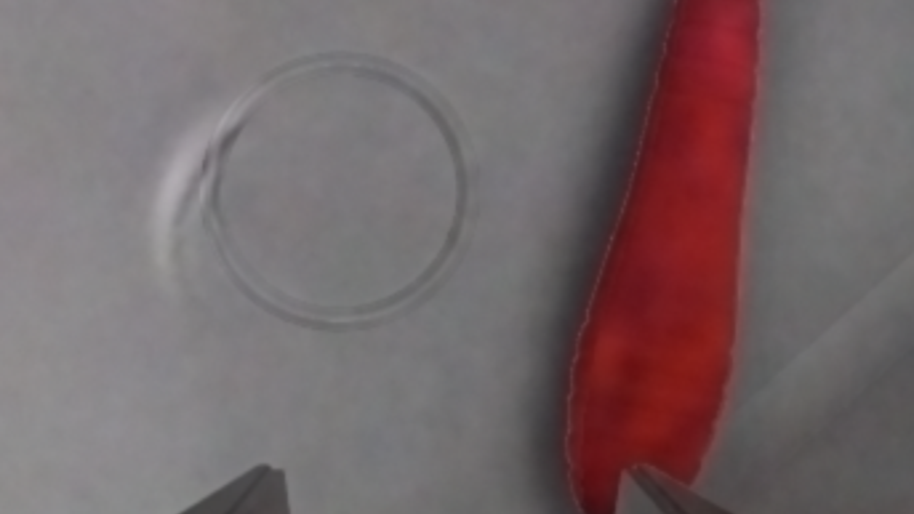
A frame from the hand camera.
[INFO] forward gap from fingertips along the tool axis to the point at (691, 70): 6.0 cm
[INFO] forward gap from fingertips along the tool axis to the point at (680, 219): 4.4 cm
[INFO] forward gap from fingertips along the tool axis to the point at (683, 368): 3.2 cm
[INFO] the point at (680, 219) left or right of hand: right
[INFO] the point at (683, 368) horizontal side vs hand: right
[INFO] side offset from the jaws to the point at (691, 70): 3.3 cm to the right
